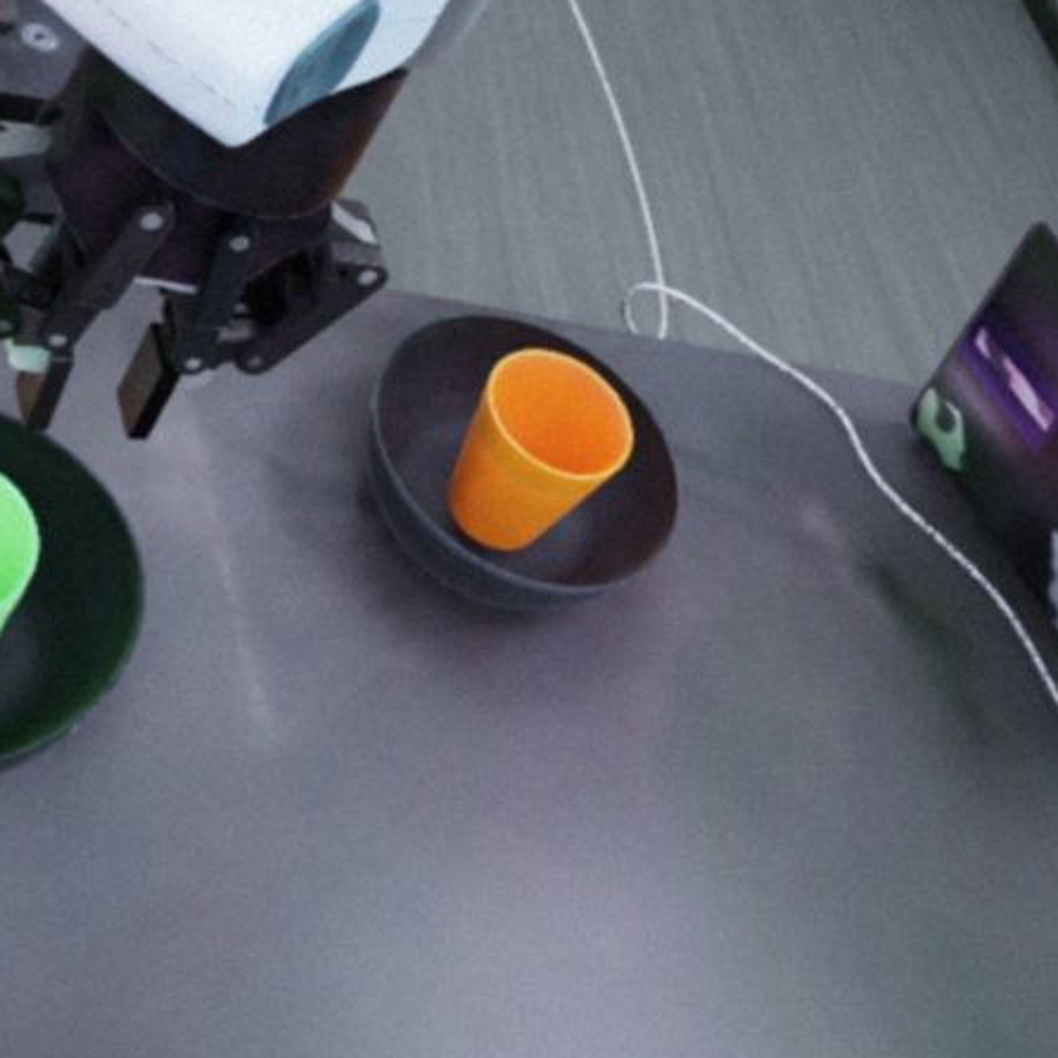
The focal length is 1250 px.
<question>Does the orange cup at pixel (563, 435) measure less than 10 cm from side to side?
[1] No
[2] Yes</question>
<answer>2</answer>
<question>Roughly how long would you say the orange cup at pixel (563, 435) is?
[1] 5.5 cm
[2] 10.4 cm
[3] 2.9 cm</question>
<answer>2</answer>
